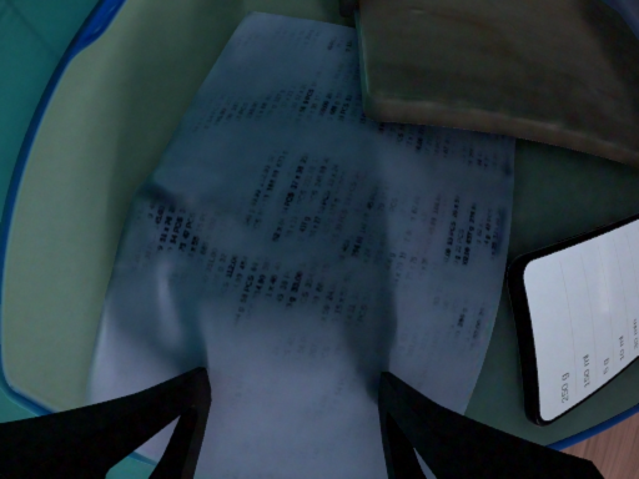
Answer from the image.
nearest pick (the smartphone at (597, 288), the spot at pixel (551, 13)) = smartphone at (597, 288)
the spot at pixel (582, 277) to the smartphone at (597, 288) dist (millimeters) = 13
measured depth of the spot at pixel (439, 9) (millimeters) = 113
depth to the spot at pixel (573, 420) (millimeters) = 90
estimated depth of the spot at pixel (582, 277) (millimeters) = 95
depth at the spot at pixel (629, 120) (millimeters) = 103
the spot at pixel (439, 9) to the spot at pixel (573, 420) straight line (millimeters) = 213
